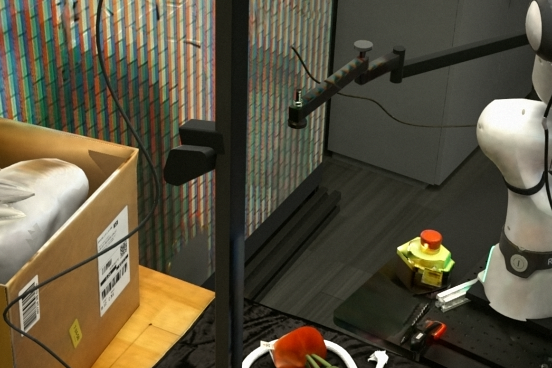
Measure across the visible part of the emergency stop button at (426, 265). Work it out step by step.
True size ≈ 10.9 cm
Opposite edges: (402, 282), (449, 251)
Apparent size = √((449 - 402)² + (282 - 251)²) = 56 px
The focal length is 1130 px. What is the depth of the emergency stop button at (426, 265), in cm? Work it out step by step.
Distance from the camera = focal length × true size / apparent size = 1130 × 10.9 / 56 = 219.9 cm
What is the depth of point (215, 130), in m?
1.10
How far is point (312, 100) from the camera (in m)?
1.92
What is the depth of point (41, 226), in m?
1.66
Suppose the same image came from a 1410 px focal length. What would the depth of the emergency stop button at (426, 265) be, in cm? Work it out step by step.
Distance from the camera = focal length × true size / apparent size = 1410 × 10.9 / 56 = 274.4 cm
